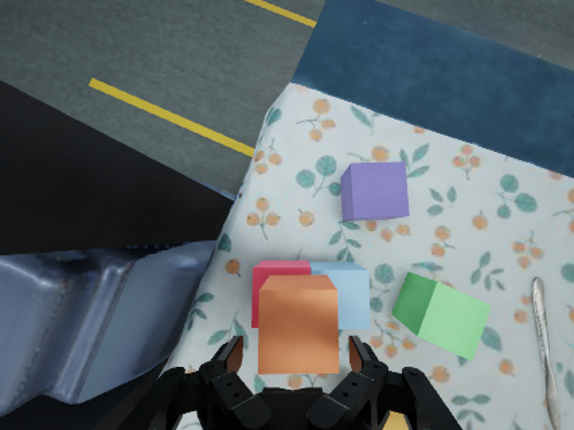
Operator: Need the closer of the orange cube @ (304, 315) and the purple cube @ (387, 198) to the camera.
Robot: The orange cube
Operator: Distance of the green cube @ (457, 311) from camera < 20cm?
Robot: No
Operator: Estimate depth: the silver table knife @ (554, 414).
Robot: About 27.7cm
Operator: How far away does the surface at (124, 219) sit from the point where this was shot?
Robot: About 32.3cm
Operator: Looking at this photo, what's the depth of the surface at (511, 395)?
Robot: About 28.5cm
